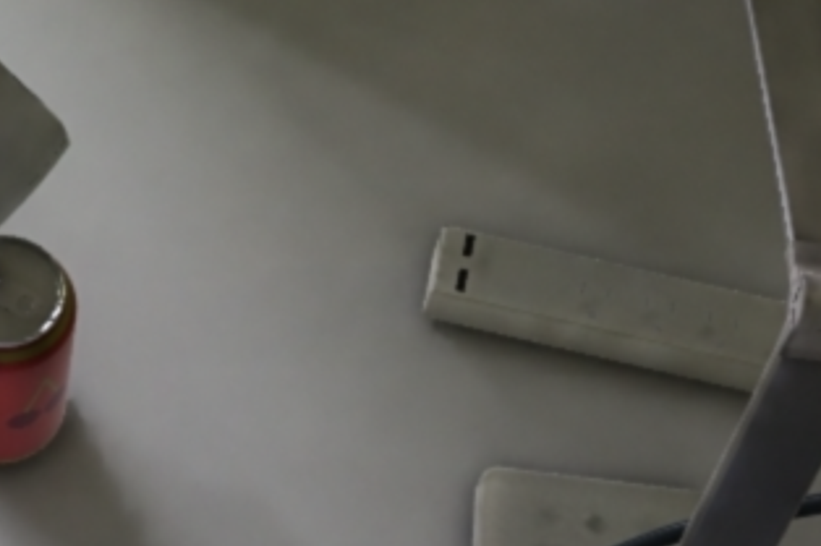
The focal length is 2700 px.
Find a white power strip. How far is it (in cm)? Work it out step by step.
Location: (529, 288)
Edge pixels: (594, 354), (615, 263)
Size in the image = sqrt((615 - 594)**2 + (354 - 263)**2) = 93 px
Physical size ~ 4.5 cm
Distance from the camera = focal length * physical size / size in the image = 2700 * 4.5 / 93 = 130.6 cm
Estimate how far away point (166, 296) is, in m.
1.326
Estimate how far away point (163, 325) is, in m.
1.318
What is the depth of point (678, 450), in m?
1.301
